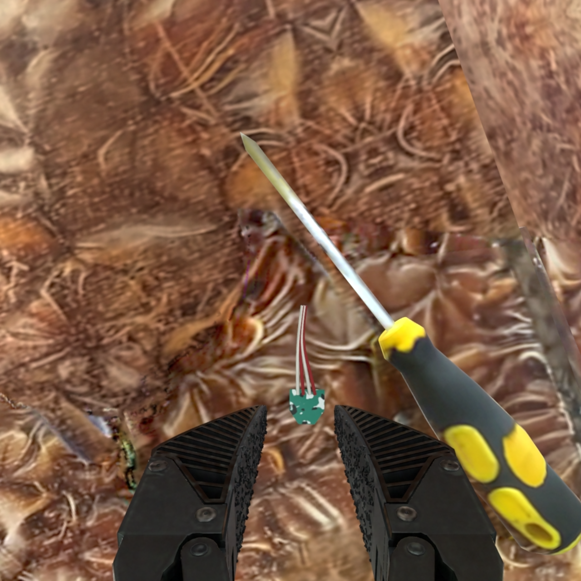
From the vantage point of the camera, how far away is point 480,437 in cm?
19.7

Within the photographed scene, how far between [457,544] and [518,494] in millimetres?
100

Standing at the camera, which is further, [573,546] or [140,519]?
[573,546]

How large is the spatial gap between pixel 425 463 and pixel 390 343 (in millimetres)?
68

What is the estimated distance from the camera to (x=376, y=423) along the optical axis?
0.551 ft

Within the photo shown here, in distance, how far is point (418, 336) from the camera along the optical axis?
20.4 cm

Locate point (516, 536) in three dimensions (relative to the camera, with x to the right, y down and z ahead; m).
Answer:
(0.089, 0.097, 0.203)

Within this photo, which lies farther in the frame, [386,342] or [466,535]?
[386,342]

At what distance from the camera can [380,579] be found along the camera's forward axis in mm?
131

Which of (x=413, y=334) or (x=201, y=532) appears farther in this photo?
(x=413, y=334)

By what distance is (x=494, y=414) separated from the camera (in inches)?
7.91

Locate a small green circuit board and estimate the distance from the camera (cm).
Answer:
[300, 406], 22.1 cm

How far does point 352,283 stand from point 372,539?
0.324 ft

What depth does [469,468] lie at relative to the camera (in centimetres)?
20.1

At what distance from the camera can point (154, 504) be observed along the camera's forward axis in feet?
0.411

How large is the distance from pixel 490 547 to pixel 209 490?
6.8 cm

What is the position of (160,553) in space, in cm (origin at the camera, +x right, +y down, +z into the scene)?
(-2.8, 5.6, 11.0)

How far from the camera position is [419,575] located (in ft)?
0.340
